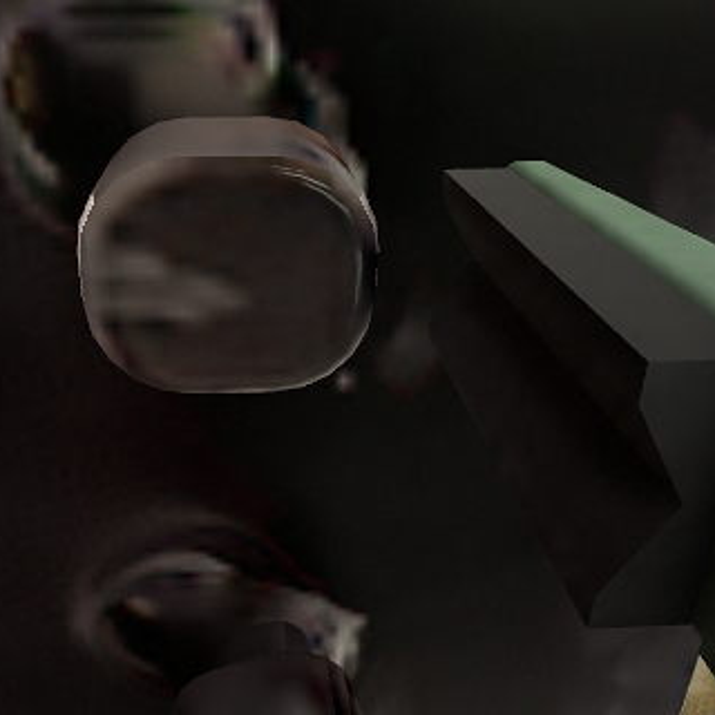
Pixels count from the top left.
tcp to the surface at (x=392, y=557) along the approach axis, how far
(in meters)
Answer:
0.022
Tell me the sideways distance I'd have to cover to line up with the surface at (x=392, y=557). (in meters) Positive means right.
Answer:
0.033
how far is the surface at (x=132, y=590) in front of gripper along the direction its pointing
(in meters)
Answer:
0.022
